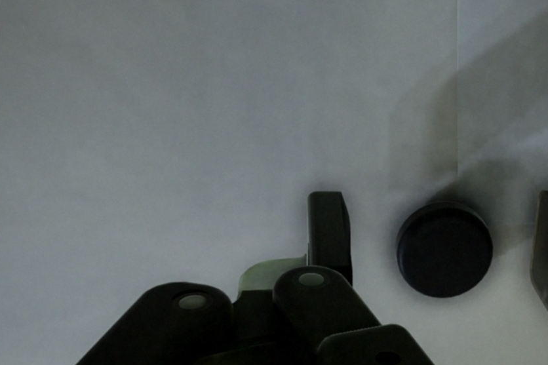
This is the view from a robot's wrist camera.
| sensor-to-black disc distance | 7 inches. |
